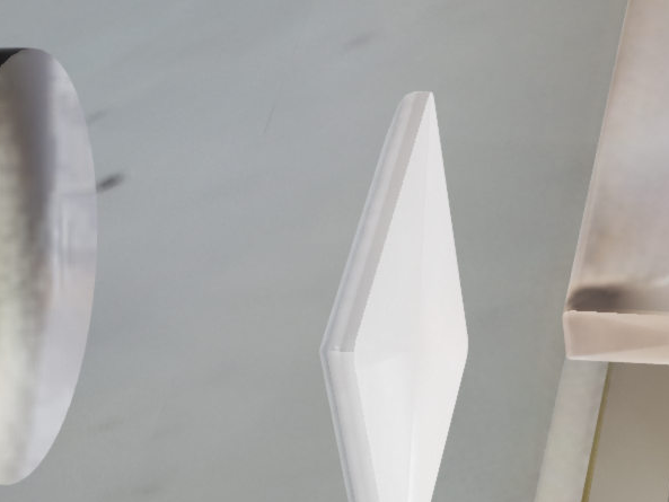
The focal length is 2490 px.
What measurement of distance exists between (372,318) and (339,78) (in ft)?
1.991

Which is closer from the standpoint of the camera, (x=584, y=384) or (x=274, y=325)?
(x=584, y=384)

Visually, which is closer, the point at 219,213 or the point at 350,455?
the point at 350,455

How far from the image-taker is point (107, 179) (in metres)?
1.079

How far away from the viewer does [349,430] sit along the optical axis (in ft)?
1.674

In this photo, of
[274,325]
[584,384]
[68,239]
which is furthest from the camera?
[274,325]

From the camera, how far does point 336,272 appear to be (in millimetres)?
1013

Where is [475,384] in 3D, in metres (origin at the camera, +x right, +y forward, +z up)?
(0.054, 0.953, -0.051)

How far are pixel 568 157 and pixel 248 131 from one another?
143 mm

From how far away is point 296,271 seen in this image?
3.335 feet

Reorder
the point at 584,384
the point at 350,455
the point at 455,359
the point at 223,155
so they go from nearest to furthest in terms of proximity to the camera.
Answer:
the point at 350,455
the point at 455,359
the point at 584,384
the point at 223,155

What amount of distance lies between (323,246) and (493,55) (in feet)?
0.459

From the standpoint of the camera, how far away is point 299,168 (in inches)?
41.98

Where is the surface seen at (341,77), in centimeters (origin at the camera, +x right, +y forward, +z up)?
(0.3, 111.1, 7.8)

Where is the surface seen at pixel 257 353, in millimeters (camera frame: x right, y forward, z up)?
(-30, 983, -40)

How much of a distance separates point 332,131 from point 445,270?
50.8cm

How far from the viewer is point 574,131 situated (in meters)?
1.060

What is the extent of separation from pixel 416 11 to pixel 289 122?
0.092 m

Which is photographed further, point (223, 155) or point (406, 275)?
point (223, 155)

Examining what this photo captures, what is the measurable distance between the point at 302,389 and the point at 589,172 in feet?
0.540

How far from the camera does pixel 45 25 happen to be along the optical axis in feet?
3.849

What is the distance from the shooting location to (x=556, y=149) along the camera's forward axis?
3.452 feet

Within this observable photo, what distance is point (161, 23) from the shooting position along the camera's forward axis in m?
1.162
